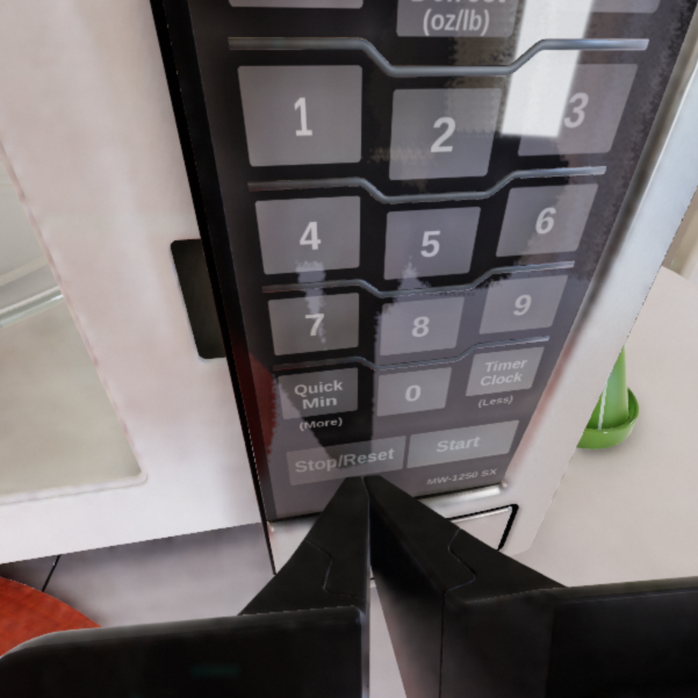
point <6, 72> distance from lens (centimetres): 7.7
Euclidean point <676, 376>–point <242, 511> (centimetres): 28.3
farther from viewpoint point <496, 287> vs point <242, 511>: point <242, 511>
